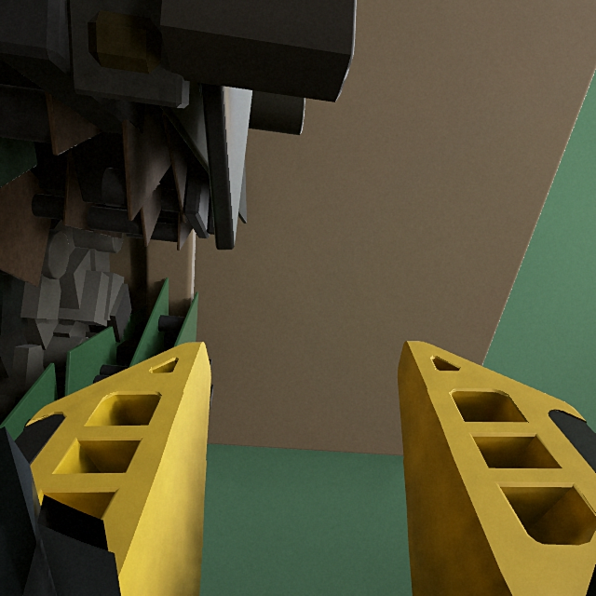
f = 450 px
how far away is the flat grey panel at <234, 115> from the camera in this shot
Estimated at 5.0 inches.

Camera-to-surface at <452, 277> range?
Its depth is about 15.2 inches.

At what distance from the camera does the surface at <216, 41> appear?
The camera is 3.2 inches from the surface at <216, 41>.

